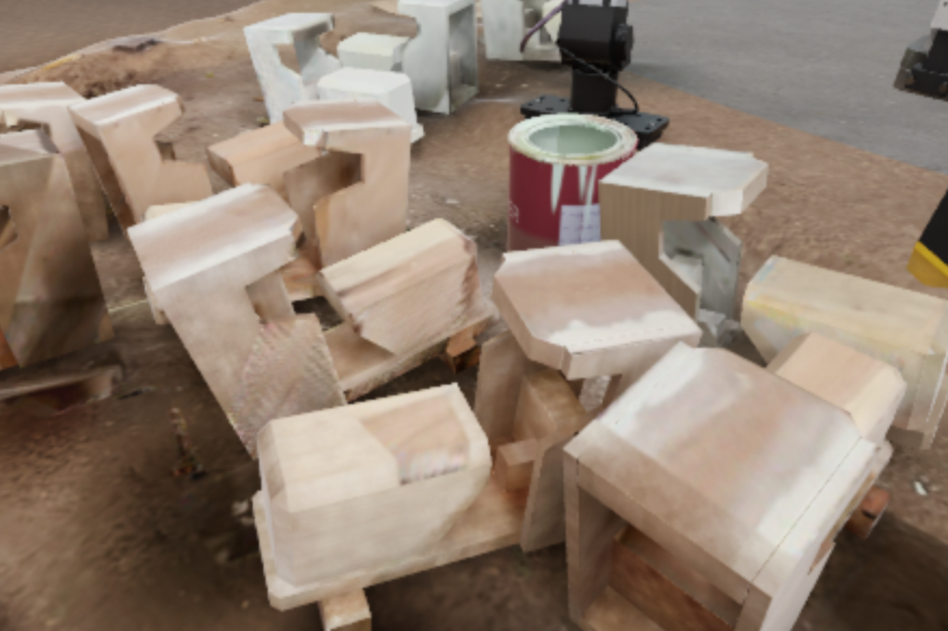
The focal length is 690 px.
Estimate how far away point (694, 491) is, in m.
0.274
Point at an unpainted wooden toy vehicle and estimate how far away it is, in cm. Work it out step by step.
Position in the image: (316, 495)
Endpoints: (267, 587), (671, 298)
Apparent span = √((671 - 267)² + (587 - 298)²) = 497 px
True span ≈ 28.1 cm
Distance = focal length × true span / apparent span = 690 × 28.1 / 497 = 39.0 cm
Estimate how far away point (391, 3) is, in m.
1.638
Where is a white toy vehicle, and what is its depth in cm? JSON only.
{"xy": [441, 65], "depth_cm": 104.9}
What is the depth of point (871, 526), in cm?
44.1
